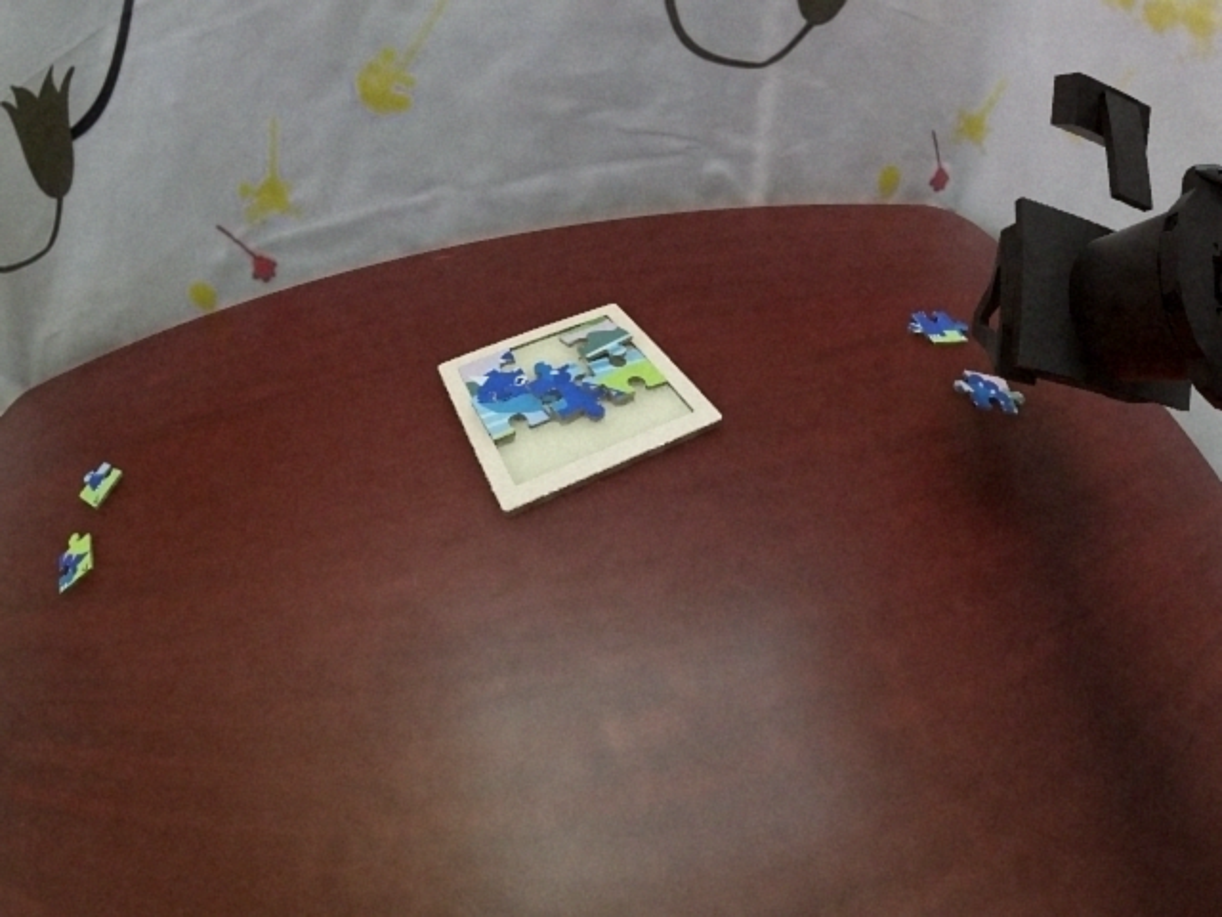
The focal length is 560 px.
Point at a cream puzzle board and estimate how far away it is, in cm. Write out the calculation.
Pixel: (663, 409)
Endpoints: (470, 443), (667, 357)
Size in the image = √((667 − 470)² + (443 − 357)²) = 215 px
Actual size ≈ 10.8 cm
Depth = focal length × actual size ÷ size in the image = 560 × 10.8 ÷ 215 = 28.1 cm
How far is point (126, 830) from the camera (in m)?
0.128
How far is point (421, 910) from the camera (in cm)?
12.8
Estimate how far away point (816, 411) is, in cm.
26.0
